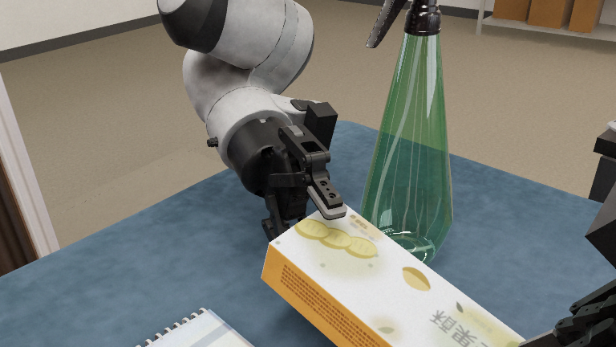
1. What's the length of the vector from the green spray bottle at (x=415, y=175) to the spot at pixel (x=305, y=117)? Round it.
Approximately 14 centimeters.
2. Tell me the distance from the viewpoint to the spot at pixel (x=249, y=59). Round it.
Approximately 56 centimeters.
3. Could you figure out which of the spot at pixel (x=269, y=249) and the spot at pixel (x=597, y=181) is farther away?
The spot at pixel (x=597, y=181).
